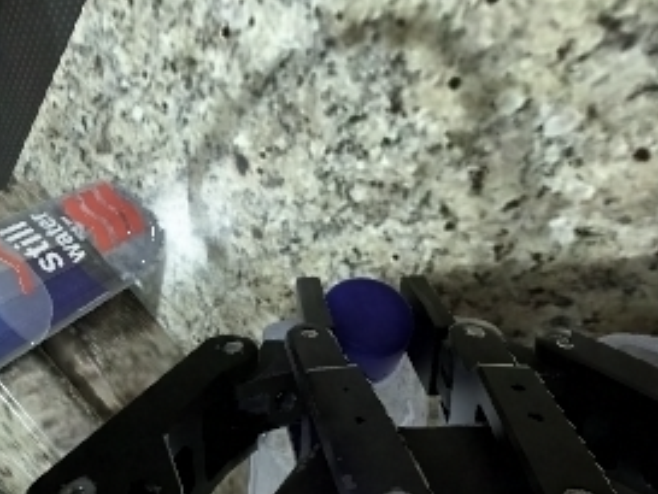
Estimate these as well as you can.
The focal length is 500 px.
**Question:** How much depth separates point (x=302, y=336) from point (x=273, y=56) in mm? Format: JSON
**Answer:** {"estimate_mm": 125}

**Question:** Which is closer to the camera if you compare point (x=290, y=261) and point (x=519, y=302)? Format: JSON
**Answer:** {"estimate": "point (x=519, y=302)"}

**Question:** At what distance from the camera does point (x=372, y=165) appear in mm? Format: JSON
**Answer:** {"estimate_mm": 248}

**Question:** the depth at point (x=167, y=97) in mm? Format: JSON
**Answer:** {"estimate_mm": 282}

